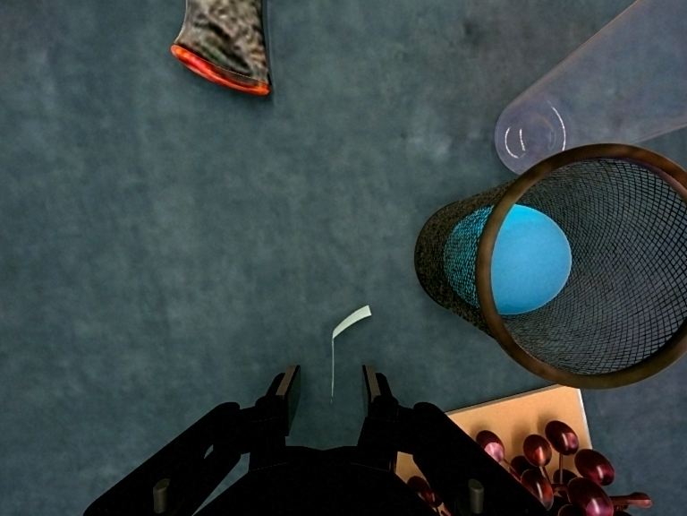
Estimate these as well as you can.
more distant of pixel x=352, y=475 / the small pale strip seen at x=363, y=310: The small pale strip seen at x=363, y=310.
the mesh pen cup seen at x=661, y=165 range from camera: 91 millimetres.
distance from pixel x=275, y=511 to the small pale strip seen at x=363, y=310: 124 millimetres.
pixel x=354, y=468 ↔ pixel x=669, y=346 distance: 119 millimetres.
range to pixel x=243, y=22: 156 millimetres.
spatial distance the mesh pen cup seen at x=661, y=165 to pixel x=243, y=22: 206 millimetres.
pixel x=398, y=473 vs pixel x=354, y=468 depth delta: 107 millimetres.
